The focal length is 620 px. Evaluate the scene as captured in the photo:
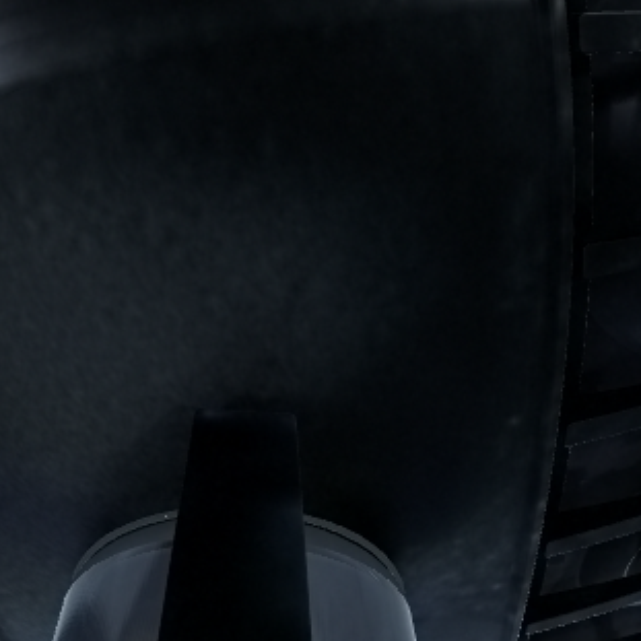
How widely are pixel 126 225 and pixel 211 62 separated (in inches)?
1.77

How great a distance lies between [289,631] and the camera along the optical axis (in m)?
0.098

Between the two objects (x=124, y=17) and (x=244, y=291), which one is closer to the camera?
(x=124, y=17)

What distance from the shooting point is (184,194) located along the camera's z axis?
142 mm

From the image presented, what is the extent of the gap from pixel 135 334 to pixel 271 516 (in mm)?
64

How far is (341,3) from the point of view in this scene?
12.4 cm

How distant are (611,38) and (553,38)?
1.6 centimetres

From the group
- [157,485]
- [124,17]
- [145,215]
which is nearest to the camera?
[124,17]

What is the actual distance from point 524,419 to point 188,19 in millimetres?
148

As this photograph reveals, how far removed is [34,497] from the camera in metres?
0.184

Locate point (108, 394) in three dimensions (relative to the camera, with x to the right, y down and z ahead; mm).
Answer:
(-60, 22, 167)

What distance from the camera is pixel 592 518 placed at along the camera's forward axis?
0.215m

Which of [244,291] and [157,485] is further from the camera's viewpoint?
[157,485]

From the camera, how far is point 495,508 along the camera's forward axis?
20.2 centimetres

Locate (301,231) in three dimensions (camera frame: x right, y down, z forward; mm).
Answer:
(-4, -22, 149)

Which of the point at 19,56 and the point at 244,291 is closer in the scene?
the point at 19,56

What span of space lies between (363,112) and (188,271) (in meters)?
0.058

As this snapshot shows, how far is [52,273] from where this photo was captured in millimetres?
148

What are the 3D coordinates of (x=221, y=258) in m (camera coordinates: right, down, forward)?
(-0.024, -0.015, 0.150)

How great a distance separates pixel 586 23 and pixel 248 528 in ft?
0.449

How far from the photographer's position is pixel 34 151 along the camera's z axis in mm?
133

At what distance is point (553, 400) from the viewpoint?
178 millimetres

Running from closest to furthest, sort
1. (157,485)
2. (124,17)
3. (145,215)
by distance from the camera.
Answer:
(124,17), (145,215), (157,485)
